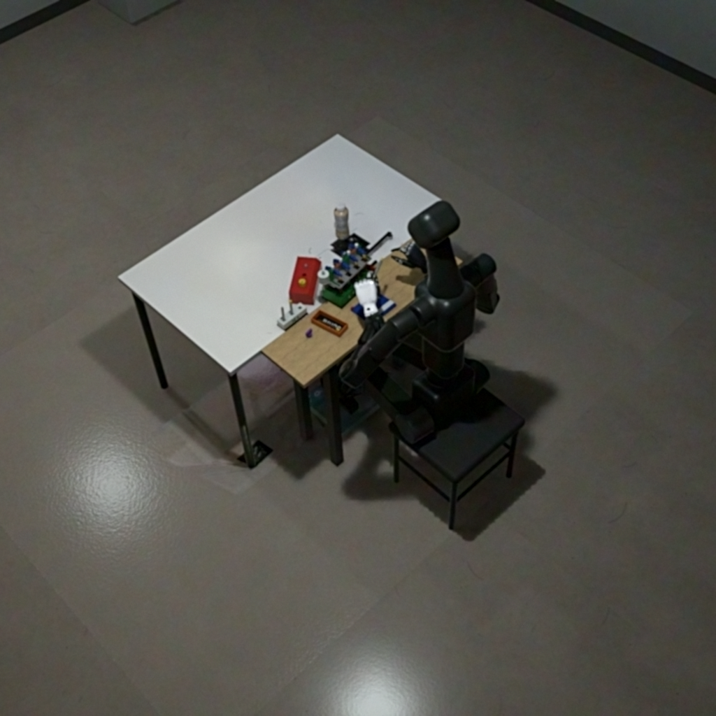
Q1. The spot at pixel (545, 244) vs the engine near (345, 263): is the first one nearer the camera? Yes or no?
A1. no

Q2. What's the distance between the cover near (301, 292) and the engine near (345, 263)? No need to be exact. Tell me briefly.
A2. That's roughly 0.2 metres.

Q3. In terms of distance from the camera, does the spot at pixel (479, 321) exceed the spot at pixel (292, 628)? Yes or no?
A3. yes

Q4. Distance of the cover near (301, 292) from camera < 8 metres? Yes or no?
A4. yes

